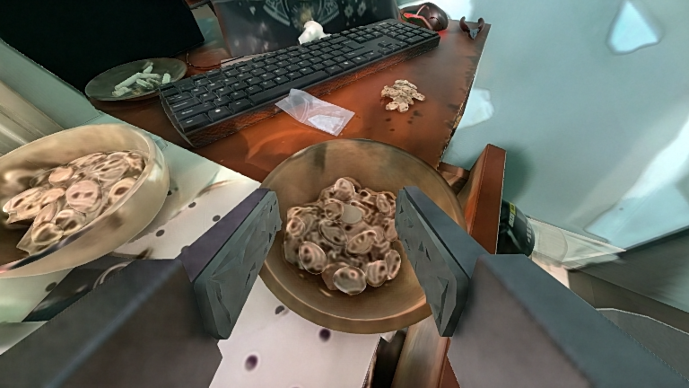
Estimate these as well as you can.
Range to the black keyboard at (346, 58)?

12.1 inches.

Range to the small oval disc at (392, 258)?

4.2 inches.

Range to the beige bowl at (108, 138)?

5.7 inches.

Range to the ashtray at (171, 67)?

12.6 inches.

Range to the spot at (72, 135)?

5.4 inches.

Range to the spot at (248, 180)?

6.6 inches.

